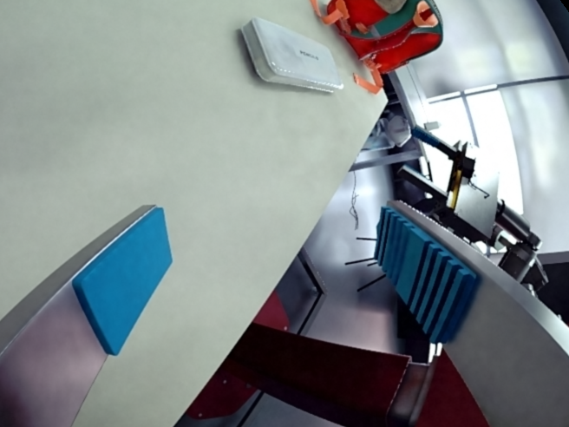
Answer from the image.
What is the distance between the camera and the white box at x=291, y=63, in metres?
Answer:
~0.275 metres.
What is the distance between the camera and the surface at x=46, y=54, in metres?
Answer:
~0.102 metres.
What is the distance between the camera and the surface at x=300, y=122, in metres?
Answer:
~0.325 metres.
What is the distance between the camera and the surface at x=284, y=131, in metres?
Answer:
~0.296 metres.
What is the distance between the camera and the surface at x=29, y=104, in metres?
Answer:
~0.098 metres.
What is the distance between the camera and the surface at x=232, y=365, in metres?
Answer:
~0.576 metres.
